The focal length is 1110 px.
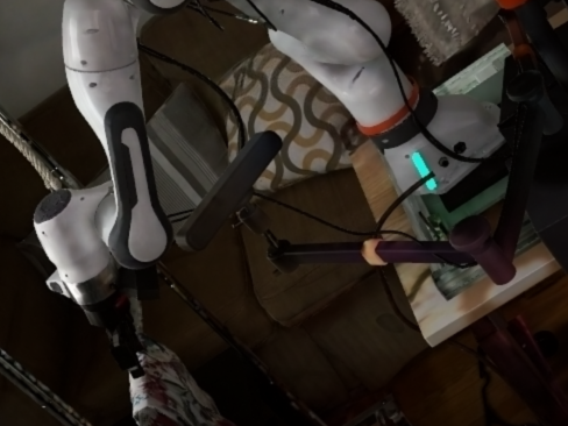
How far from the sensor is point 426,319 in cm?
178.4

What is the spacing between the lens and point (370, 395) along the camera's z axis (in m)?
2.83

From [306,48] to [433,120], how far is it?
0.848 feet

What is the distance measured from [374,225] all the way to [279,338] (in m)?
0.39

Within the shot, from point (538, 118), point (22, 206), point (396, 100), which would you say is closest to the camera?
point (538, 118)

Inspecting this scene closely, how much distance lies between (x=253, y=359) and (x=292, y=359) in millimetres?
301

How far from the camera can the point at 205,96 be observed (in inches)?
123.88

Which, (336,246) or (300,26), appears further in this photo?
(300,26)

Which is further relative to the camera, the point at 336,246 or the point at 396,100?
the point at 396,100

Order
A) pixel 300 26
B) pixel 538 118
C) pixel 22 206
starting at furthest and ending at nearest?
pixel 22 206 > pixel 300 26 > pixel 538 118

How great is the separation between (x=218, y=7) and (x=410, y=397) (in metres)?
1.17

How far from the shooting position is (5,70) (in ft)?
11.34

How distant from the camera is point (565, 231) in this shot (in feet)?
5.24

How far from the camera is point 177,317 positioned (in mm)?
2757

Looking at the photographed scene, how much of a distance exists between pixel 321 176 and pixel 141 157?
1.15 meters

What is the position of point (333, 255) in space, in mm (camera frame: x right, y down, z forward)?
(56, 48, 1252)

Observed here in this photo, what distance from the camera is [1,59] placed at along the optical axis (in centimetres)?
343.7

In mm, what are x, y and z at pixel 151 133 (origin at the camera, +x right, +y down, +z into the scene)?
(-358, -216, 2999)

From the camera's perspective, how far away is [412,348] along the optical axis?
2809 millimetres

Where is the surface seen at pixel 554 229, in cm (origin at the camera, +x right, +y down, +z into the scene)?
(38.7, 2.4, 159.6)

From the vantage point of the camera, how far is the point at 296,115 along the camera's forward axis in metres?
2.73

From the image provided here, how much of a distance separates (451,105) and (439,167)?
10.7 cm
